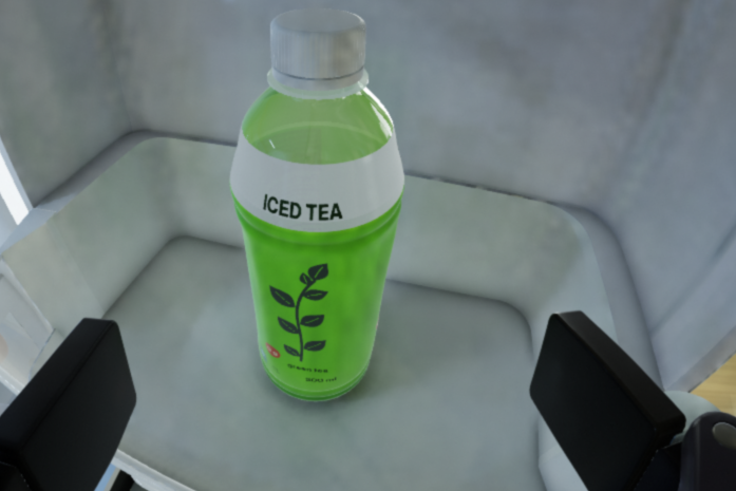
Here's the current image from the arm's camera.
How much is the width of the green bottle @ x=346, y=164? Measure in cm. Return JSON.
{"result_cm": 6.0}
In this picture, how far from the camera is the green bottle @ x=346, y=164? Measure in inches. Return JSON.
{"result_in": 5.0}
